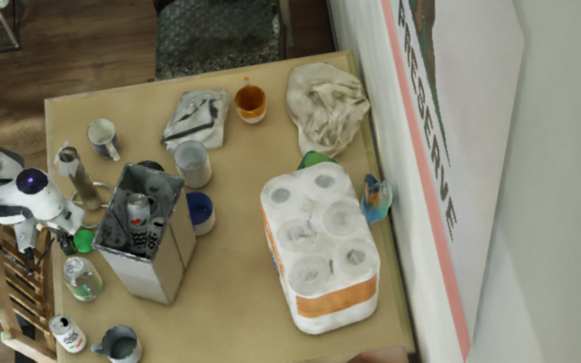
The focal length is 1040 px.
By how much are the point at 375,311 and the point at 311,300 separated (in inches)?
12.35

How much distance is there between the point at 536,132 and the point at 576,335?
0.219m

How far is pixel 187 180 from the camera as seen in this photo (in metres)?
2.763

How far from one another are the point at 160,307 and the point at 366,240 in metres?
0.604

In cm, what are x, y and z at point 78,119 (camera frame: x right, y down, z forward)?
(-59.4, -17.4, 292.5)

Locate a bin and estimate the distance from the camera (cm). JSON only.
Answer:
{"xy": [168, 258], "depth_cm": 250.3}

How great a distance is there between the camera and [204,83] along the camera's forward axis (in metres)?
2.954

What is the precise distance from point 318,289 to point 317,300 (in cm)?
3.8

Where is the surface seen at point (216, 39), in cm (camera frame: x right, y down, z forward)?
(-23.9, -45.9, 337.2)

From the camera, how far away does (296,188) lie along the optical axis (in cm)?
247.0

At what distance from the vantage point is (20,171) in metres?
2.482

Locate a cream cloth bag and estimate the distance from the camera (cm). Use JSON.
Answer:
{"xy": [339, 114], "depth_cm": 278.1}

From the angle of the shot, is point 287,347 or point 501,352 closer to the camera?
point 501,352

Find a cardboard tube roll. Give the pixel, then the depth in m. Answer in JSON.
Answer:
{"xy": [83, 189], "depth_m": 2.673}

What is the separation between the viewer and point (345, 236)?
2.407 m

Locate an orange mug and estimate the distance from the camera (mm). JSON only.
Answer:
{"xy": [251, 100], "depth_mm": 2887}

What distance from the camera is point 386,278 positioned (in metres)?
2.668

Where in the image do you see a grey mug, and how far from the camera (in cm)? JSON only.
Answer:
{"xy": [117, 348], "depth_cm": 262.3}

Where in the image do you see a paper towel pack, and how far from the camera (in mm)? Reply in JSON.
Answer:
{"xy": [327, 296], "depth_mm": 2374}

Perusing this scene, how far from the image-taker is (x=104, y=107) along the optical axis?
293.7cm

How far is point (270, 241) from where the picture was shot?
101.64 inches

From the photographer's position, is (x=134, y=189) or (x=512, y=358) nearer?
(x=512, y=358)
